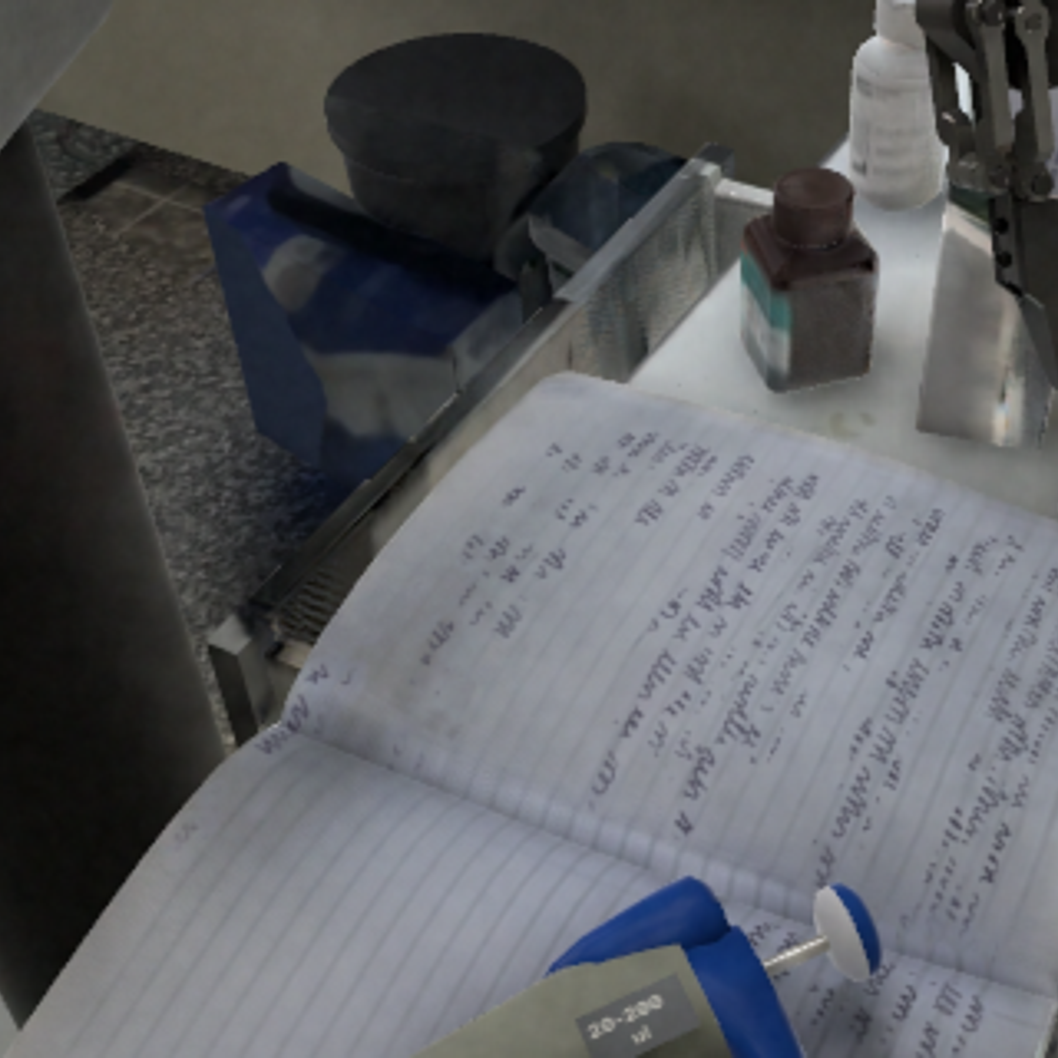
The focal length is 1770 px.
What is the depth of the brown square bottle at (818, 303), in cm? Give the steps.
Real size ≈ 4.8 cm
Edge pixels: (740, 301), (875, 306)
Apparent size = √((875 - 740)² + (306 - 301)²) = 135 px
Distance = focal length · real size / apparent size = 1770 · 4.8 / 135 = 62.9 cm
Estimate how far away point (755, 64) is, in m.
1.883
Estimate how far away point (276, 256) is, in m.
1.738
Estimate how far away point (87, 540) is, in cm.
64.6
